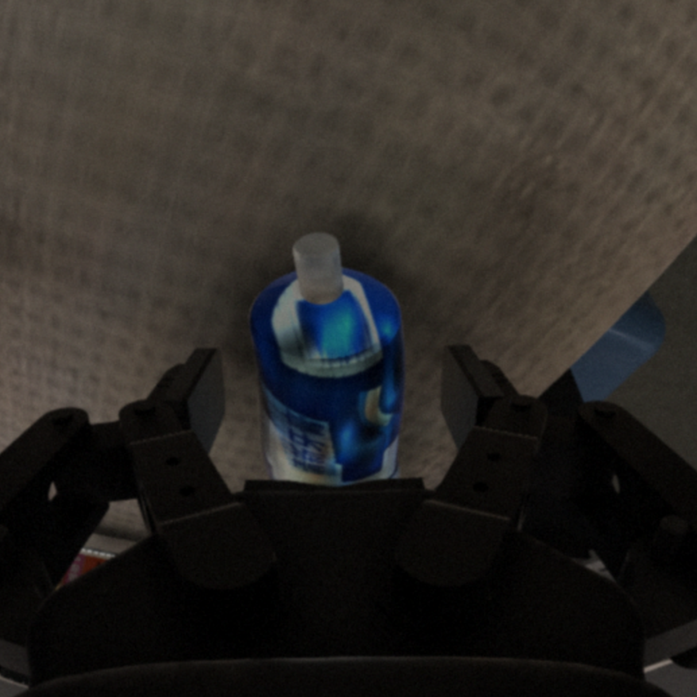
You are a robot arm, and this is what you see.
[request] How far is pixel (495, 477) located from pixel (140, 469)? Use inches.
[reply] 2.2 in
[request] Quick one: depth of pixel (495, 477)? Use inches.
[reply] 3.1 in
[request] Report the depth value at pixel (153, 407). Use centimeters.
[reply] 10.6 cm
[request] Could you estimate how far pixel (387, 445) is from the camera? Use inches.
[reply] 6.2 in
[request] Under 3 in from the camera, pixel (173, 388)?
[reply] No
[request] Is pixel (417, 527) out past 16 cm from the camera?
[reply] No
